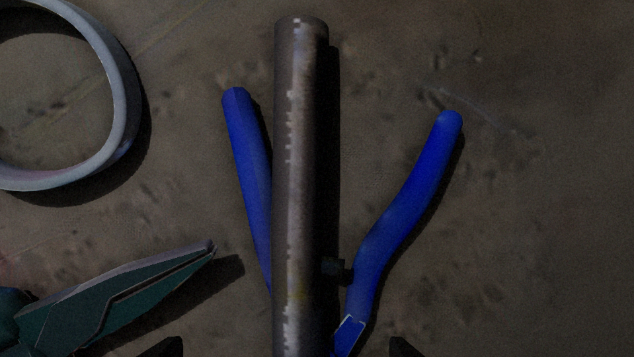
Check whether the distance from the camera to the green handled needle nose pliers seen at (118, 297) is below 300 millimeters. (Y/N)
Y

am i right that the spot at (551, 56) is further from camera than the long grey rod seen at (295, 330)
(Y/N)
Y

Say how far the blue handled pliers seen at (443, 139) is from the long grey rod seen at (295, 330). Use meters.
about 0.080 meters

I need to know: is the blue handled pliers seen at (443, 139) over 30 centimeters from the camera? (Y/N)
N

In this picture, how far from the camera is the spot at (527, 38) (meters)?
about 0.136 meters

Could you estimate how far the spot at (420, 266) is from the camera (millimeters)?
about 141 millimeters

